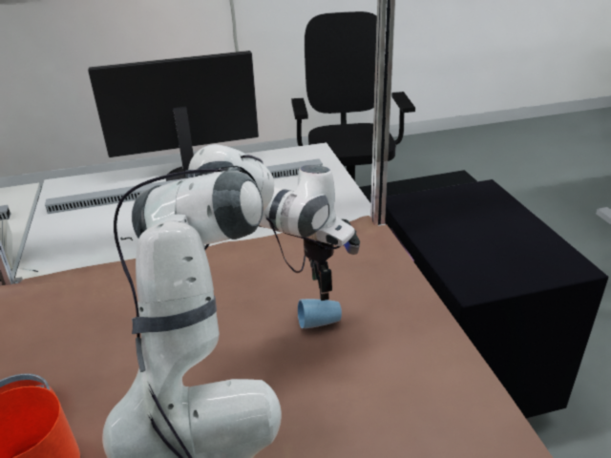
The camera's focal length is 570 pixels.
Question: Q: distance between the point at (214,134) and the blue cup at (323,312)?
Options: 0.31 meters | 0.47 meters | 0.71 meters | 1.07 meters
Answer: 1.07 meters

Question: Which one is closer up, the point at (228,113) or the blue cup at (323,312)?
Options: the point at (228,113) | the blue cup at (323,312)
Answer: the blue cup at (323,312)

Question: Order the point at (101,197) and the point at (473,351) by distance to the camera: which is closest?
Options: the point at (101,197) | the point at (473,351)
Answer: the point at (473,351)

